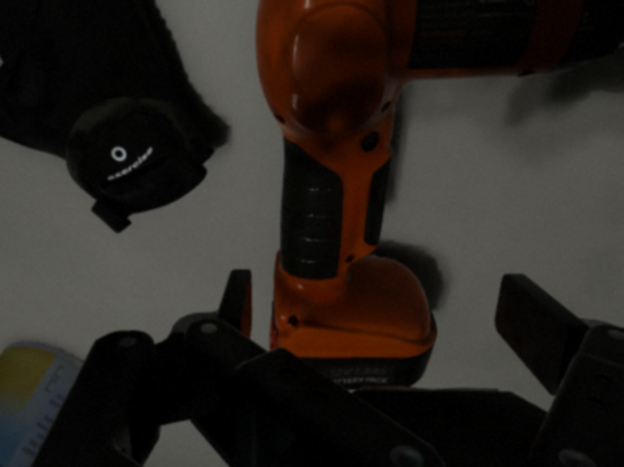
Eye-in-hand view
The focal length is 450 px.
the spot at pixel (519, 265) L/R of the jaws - right
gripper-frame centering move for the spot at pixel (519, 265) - 13.0 cm right / 4.9 cm down
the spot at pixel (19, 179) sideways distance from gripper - 22.7 cm left
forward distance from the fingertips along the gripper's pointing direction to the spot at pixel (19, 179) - 16.7 cm
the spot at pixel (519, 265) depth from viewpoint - 31.0 cm
